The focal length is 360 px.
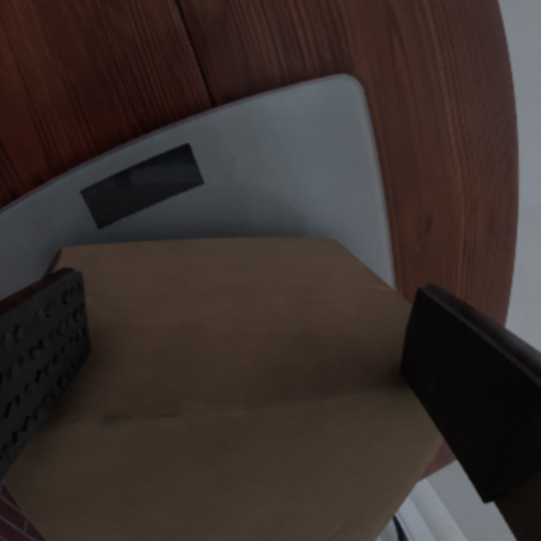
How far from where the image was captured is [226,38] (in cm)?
17.3

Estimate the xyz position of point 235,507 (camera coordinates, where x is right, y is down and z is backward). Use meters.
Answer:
(-0.009, 0.069, -0.089)

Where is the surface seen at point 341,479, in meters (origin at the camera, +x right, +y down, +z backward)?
(0.023, 0.065, -0.098)

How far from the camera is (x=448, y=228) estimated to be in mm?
270

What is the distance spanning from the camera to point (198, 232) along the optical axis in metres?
0.189

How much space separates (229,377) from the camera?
84mm

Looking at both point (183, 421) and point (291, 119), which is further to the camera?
point (291, 119)

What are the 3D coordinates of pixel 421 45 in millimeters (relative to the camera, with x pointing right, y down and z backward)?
(105, -155, -202)

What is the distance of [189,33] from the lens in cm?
16.8

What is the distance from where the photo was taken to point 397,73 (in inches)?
8.14

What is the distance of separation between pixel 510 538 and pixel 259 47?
0.637m

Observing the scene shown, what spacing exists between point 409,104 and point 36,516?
28.5cm

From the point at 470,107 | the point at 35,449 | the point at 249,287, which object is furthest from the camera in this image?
the point at 470,107

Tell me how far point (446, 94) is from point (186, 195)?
199mm

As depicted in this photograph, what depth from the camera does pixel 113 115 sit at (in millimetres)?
168

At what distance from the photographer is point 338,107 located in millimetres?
183

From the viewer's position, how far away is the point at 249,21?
0.565 feet

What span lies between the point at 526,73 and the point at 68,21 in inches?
16.73

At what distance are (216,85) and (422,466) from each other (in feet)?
0.686

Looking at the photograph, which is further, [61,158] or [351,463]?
[61,158]

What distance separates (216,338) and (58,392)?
4.6 cm

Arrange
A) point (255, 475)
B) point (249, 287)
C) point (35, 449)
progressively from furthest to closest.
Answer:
point (249, 287)
point (255, 475)
point (35, 449)

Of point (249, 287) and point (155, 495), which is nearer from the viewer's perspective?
point (155, 495)
